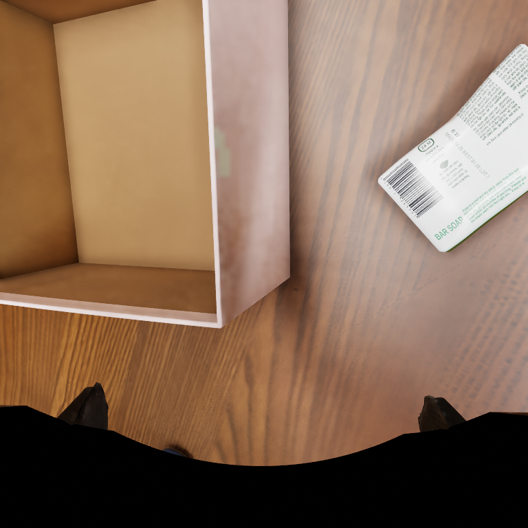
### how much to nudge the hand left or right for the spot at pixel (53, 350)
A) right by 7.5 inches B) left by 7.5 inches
B)

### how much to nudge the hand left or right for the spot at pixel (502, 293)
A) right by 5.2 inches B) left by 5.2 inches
A)

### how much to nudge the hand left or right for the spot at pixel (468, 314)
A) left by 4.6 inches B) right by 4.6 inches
B)

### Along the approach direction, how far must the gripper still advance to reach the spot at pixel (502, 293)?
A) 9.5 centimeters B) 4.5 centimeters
A)

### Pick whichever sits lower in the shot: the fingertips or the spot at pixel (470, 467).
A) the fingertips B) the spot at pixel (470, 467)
B)

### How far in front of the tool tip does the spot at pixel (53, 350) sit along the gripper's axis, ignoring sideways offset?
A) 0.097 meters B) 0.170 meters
B)

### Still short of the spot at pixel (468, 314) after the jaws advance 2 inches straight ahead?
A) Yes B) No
A)

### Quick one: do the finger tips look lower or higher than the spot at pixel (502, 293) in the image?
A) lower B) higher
A)

